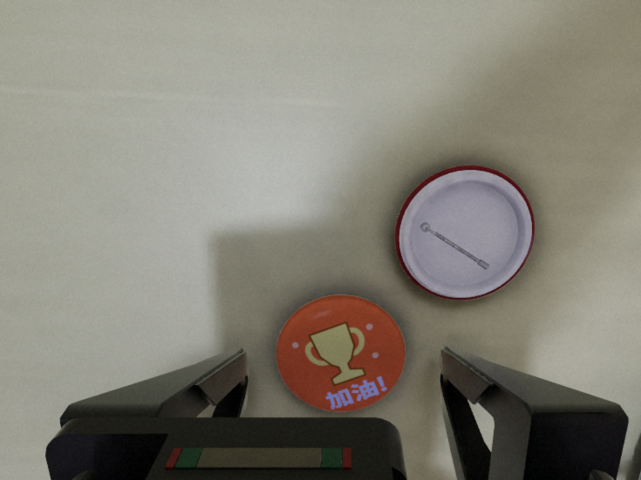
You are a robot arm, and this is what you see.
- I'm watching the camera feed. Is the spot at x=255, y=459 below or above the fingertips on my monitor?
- Below.
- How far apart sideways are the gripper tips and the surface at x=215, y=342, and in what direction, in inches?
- Left 2.0 inches.
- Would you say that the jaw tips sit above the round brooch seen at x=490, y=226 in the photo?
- No.
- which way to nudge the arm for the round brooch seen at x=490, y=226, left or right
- Right.
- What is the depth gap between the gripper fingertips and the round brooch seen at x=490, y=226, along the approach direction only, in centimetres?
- 1.1 centimetres.
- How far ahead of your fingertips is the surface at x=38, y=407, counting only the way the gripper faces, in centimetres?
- 1.2 centimetres.
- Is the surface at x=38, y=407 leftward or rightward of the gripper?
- Left.
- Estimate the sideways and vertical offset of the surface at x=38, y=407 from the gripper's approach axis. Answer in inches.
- Left 5.0 inches, then down 1.0 inches.
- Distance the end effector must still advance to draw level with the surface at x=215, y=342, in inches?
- 0.6 inches.
